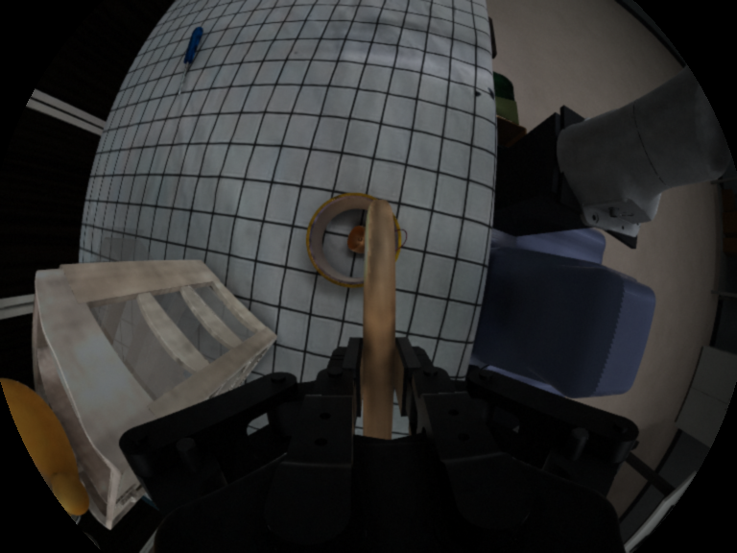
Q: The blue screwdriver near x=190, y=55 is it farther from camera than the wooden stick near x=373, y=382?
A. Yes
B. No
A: A
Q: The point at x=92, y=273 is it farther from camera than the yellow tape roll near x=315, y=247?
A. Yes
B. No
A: B
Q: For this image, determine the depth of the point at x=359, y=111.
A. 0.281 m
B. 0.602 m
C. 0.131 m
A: A
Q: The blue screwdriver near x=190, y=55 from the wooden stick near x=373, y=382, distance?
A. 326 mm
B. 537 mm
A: B
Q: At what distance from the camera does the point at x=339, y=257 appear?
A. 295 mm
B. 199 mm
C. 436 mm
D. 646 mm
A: A
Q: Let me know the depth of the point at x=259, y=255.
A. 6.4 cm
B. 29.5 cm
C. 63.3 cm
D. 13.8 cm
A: B
